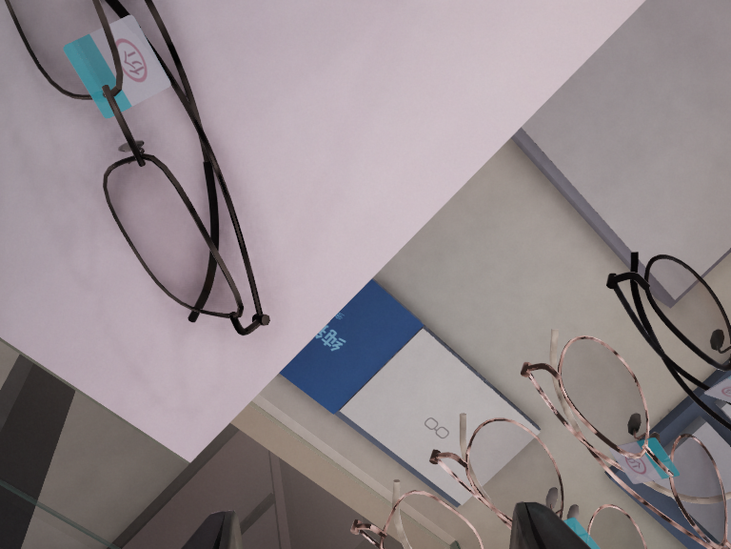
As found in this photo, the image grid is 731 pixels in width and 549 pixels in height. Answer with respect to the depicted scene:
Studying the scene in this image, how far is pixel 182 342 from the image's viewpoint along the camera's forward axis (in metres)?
0.226

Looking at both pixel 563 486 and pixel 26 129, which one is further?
pixel 563 486

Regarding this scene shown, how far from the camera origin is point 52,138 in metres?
0.198

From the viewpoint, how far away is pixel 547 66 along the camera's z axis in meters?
0.217

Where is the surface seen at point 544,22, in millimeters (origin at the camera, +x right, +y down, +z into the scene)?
(52, -73, 212)

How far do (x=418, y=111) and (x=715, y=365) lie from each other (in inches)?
5.44

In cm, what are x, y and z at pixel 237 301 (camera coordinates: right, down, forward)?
(-3.4, 0.7, 19.6)

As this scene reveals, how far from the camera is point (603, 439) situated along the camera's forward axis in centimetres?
25.2

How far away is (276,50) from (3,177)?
0.270ft

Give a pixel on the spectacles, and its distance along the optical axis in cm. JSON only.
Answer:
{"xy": [136, 192], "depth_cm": 19.1}

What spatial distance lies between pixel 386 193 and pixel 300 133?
32mm

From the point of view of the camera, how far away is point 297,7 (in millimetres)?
198

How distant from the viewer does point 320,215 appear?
0.721 feet

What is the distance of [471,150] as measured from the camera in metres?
0.221

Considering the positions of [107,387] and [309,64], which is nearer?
[309,64]

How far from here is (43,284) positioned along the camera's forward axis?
0.211 m

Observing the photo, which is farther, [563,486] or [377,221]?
[563,486]

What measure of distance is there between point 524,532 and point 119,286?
163 mm
